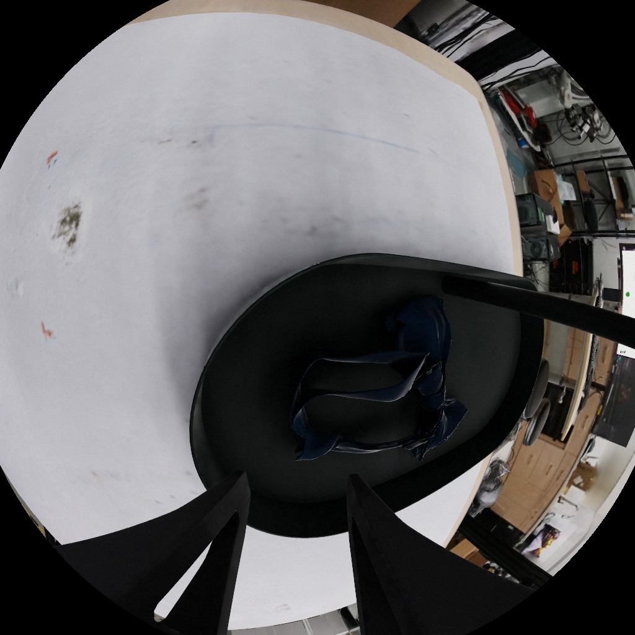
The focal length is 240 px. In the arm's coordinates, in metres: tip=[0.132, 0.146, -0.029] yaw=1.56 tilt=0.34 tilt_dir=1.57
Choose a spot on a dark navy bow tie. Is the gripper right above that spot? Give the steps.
Dark navy bow tie: pixel (405, 327)
Spot straight below the gripper: (273, 424)
Error right in the picture ≈ 0.067 m
Error up in the picture ≈ 0.046 m
Picture right, in the arm's axes = (cos(yaw), sin(yaw)) = (cos(1.56), sin(1.56)) = (0.011, 1.000)
Picture up, in the arm's axes = (-sin(yaw), cos(yaw)) = (-1.000, 0.011)
Move = error right × picture right + error up × picture up = 0.067 × (0.011, 1.000) + 0.046 × (-1.000, 0.011) = (-0.045, 0.068) m
Target = tip + move = (0.132, 0.146) + (-0.045, 0.068) = (0.087, 0.214) m
Length of the move = √((-0.045)² + 0.068²) = 0.082 m
Lined up (within 0.02 m)? 0.082 ≥ 0.02, so no
